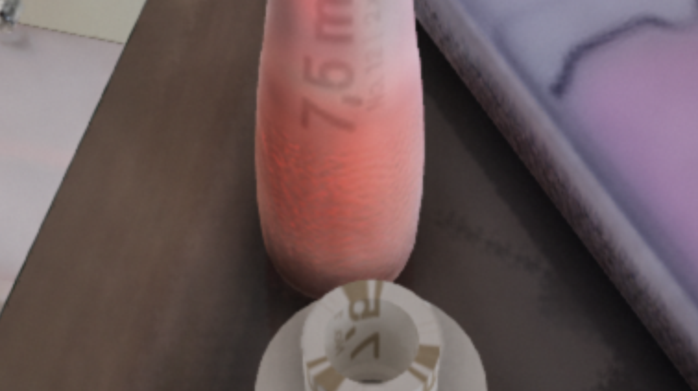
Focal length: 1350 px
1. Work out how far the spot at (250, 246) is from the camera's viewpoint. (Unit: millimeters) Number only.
197
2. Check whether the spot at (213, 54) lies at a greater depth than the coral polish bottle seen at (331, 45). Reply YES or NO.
YES
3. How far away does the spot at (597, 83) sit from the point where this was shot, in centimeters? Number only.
21.1
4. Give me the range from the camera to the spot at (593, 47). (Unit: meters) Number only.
0.216
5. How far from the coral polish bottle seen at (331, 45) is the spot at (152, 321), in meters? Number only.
0.060
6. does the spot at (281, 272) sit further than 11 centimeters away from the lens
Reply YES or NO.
YES
